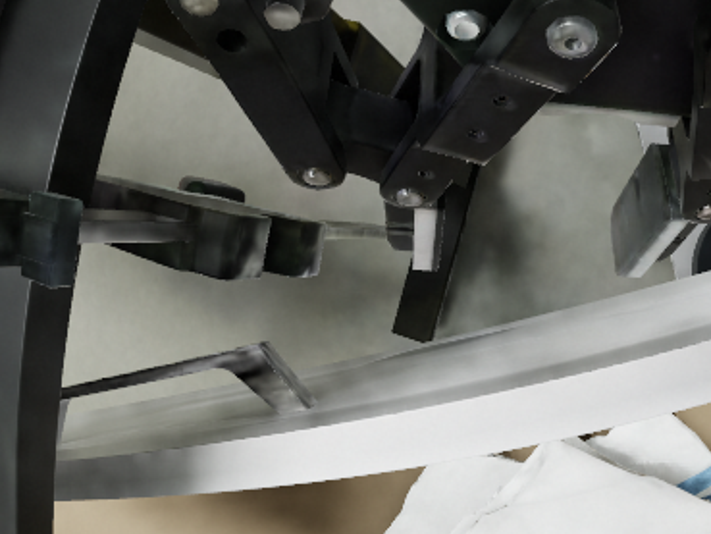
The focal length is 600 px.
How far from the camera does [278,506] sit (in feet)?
1.248

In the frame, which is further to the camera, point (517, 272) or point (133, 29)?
point (517, 272)

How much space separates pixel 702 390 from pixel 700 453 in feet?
0.579

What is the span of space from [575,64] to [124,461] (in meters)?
0.212

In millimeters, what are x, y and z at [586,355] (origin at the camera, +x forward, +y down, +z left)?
(181, 29, -73)

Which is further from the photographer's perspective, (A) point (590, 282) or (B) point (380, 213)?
(B) point (380, 213)

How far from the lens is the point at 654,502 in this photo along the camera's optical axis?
9.94 inches

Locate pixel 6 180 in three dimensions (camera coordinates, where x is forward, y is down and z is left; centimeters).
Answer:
(12.8, -2.0, 8.4)

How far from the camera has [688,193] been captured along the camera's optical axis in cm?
10.9

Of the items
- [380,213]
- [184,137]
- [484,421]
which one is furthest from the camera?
[184,137]

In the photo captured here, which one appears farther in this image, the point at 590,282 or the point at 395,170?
the point at 590,282

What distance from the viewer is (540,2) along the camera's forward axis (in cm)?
6.4

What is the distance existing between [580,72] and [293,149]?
0.054 meters

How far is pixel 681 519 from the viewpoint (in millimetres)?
245

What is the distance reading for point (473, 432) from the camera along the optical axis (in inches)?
6.67

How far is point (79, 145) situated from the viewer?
0.127 m

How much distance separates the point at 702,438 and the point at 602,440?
60mm

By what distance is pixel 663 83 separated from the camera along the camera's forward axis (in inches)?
3.29

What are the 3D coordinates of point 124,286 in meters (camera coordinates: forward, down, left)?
(1.314, 0.044, 0.529)

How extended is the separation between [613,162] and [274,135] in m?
0.977

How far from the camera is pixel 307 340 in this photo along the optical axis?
1.159 m

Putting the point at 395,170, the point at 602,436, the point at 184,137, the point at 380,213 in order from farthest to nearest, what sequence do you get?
the point at 184,137
the point at 380,213
the point at 602,436
the point at 395,170

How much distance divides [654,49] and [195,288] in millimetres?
1230
